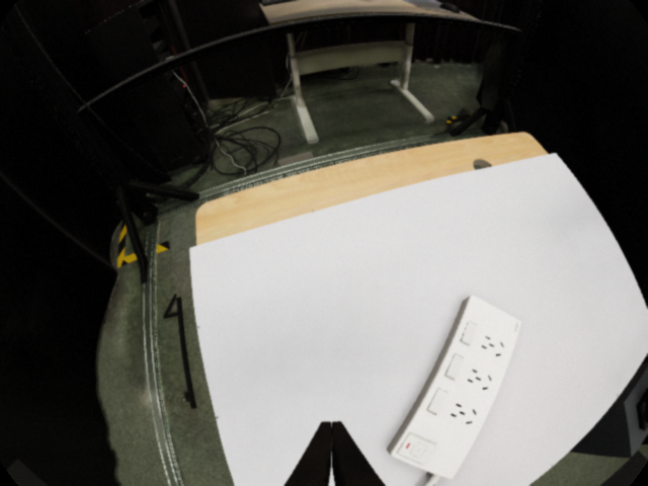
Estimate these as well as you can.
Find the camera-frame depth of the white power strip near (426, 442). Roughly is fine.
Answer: roughly 22 cm
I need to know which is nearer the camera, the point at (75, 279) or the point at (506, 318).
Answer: the point at (506, 318)
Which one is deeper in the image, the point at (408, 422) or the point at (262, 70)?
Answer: the point at (262, 70)
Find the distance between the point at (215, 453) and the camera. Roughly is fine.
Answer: roughly 73 cm
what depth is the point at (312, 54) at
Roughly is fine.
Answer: roughly 131 cm
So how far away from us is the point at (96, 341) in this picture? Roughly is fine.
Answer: roughly 91 cm
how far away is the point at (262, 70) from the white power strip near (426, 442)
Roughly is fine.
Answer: roughly 178 cm
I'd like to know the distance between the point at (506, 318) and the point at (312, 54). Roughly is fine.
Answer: roughly 161 cm
